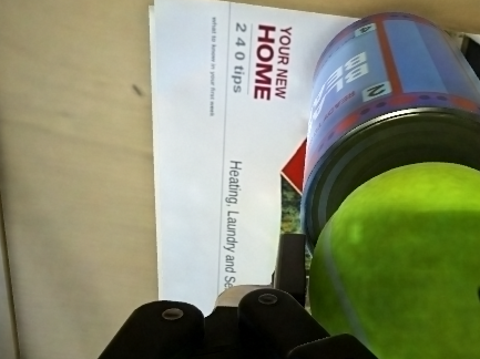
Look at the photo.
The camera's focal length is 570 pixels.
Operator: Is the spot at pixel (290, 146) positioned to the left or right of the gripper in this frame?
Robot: The answer is left.
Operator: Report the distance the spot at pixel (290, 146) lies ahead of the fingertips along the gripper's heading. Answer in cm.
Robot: I'd say 12.6 cm.
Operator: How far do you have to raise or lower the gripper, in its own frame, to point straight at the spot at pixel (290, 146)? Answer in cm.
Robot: The spot at pixel (290, 146) is 0.2 cm up.
